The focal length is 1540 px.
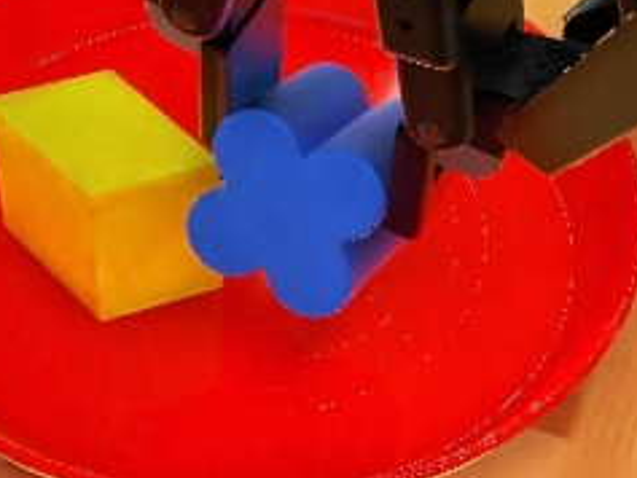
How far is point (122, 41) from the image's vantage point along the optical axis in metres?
0.41

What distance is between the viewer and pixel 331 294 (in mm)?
294

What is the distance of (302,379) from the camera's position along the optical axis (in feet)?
1.09

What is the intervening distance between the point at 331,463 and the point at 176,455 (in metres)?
0.03

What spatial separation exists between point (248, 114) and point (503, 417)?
9.0 centimetres

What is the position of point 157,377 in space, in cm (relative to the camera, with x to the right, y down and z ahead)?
(-3.4, 3.0, 33.1)

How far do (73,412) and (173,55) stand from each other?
11.9 cm

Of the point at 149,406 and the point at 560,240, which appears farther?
the point at 560,240

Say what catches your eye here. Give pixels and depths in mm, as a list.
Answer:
- blue block (315, 189): 288 mm
- yellow block (92, 143): 324 mm

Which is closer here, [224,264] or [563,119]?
[563,119]

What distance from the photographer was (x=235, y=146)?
0.954 ft

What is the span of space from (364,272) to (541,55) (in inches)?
2.54

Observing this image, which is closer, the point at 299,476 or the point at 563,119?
the point at 563,119

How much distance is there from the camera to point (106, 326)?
341 millimetres

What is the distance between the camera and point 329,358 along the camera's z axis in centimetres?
33.7

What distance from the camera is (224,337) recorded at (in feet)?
1.11

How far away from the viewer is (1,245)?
35.6 centimetres

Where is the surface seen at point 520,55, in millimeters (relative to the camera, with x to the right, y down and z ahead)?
(34, -31, 255)
